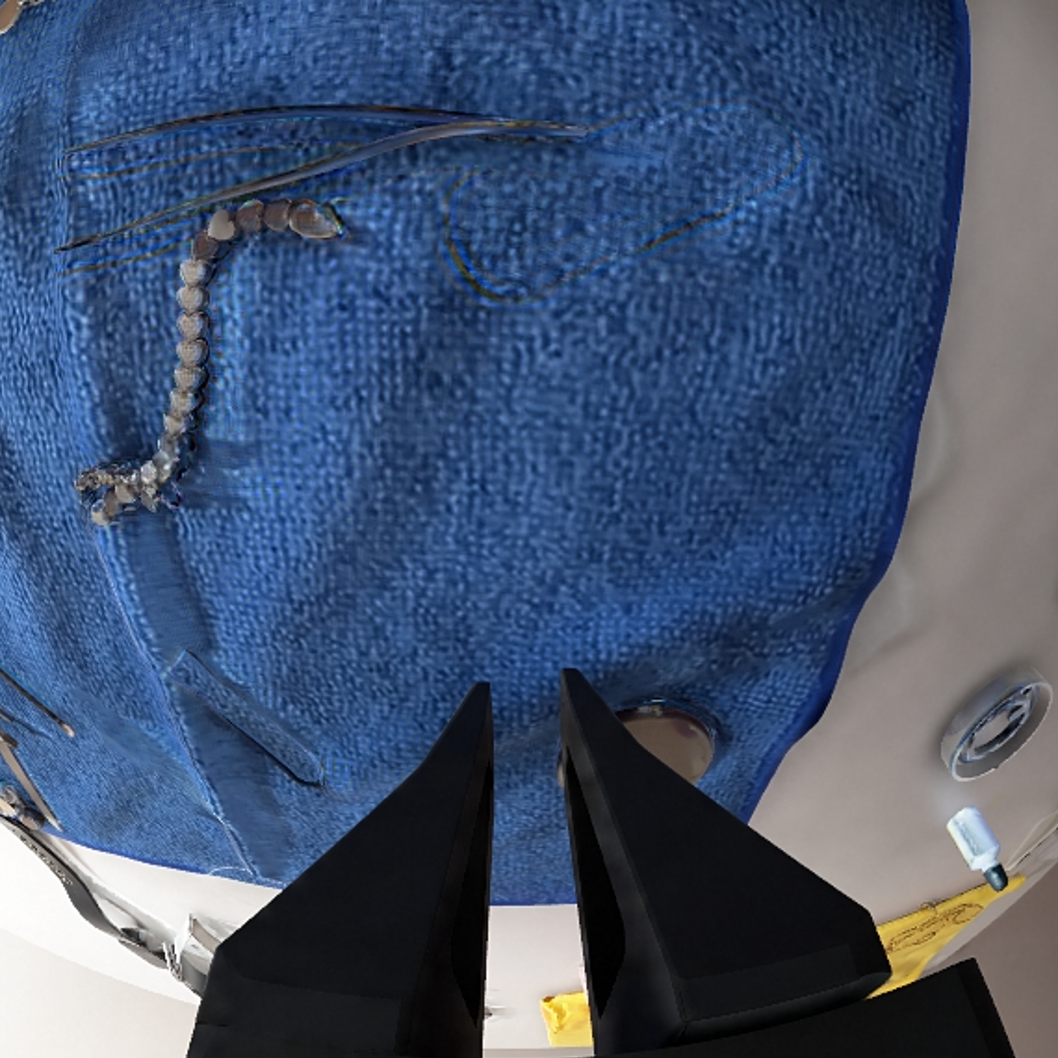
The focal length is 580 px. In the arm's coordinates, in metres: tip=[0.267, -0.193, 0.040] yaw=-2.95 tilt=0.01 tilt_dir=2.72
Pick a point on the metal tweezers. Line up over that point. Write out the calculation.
Metal tweezers: pixel (459, 119)
Going straight down, the gripper lands at: (523, 651)
Error right in the image ≈ -0.007 m
Error up in the image ≈ 0.101 m
Image right, in the arm's axes = (cos(yaw), sin(yaw)) = (cos(-2.95), sin(-2.95)) = (-0.982, -0.190)
Image up, in the arm's axes = (-sin(yaw), cos(yaw)) = (0.190, -0.982)
Move = error right · image right + error up · image up = -0.007 · (-0.982, -0.190) + 0.101 · (0.190, -0.982) = (0.026, -0.098) m
Target = tip + move = (0.267, -0.193) + (0.026, -0.098) = (0.293, -0.291) m
Length of the move = √(0.026² + (-0.098)²) = 0.101 m
Lined up before moving (within 0.02 m)? 0.101 ≥ 0.02, so no
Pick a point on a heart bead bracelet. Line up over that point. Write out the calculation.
Heart bead bracelet: pixel (193, 297)
Going straight down, the gripper lands at: (523, 651)
Error right in the image ≈ -0.054 m
Error up in the image ≈ 0.079 m
Image right, in the arm's axes = (cos(yaw), sin(yaw)) = (cos(-2.95), sin(-2.95)) = (-0.982, -0.190)
Image up, in the arm's axes = (-sin(yaw), cos(yaw)) = (0.190, -0.982)
Move = error right · image right + error up · image up = -0.054 · (-0.982, -0.190) + 0.079 · (0.190, -0.982) = (0.068, -0.067) m
Target = tip + move = (0.267, -0.193) + (0.068, -0.067) = (0.335, -0.260) m
Length of the move = √(0.068² + (-0.067)²) = 0.095 m
Lined up before moving (within 0.02 m)? 0.095 ≥ 0.02, so no
